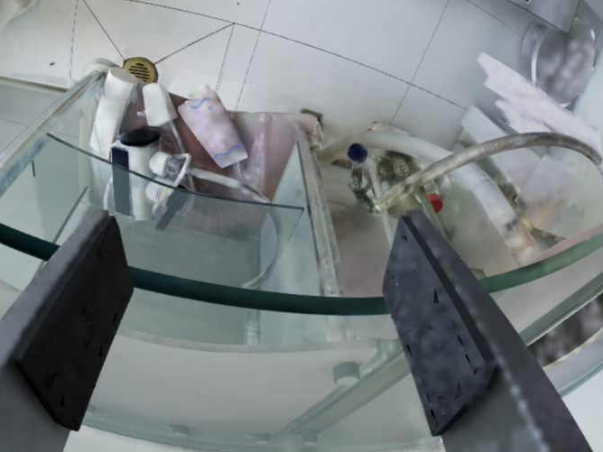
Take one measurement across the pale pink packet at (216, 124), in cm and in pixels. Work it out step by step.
Actual size ≈ 6.2 cm
Opposite edges: (196, 137), (230, 117)
Size in pixels = √((230 − 196)² + (137 − 117)²) = 39 px
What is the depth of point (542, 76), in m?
0.862
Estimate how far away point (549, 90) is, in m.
0.847
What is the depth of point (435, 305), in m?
0.055
